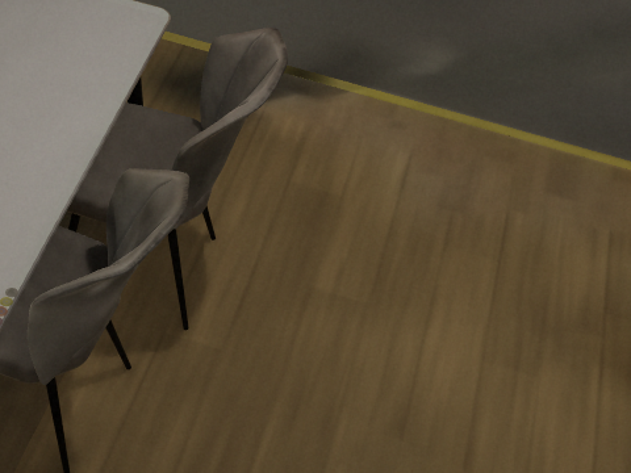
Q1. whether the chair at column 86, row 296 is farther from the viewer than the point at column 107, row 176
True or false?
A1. False.

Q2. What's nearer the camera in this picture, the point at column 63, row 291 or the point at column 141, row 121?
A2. The closer one is the point at column 63, row 291.

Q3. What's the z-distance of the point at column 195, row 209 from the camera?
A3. Roughly 2.92 metres.

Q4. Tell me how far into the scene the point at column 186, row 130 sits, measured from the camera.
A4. That's 3.07 metres.

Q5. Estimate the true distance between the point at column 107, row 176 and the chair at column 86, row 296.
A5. Around 0.66 metres.

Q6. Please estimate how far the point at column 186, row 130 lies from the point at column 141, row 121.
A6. That's roughly 0.13 metres.

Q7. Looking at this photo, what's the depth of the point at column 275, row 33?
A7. Depth: 2.78 metres.

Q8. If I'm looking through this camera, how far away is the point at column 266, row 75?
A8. It's about 2.71 metres away.

